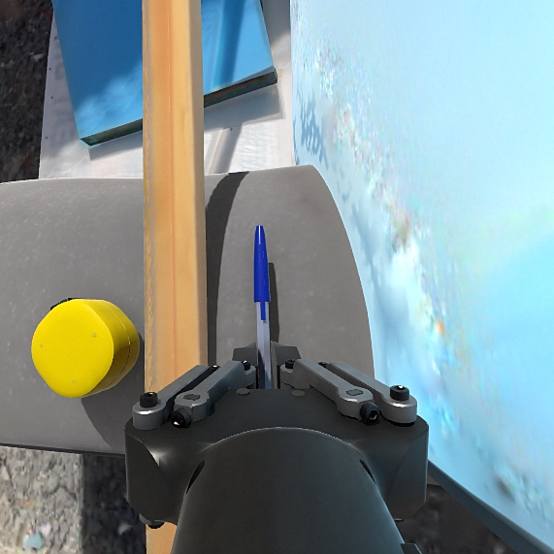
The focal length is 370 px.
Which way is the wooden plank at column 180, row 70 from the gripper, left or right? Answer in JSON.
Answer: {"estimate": "left"}
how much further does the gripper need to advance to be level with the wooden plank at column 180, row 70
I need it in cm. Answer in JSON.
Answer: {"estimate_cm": 2.2}
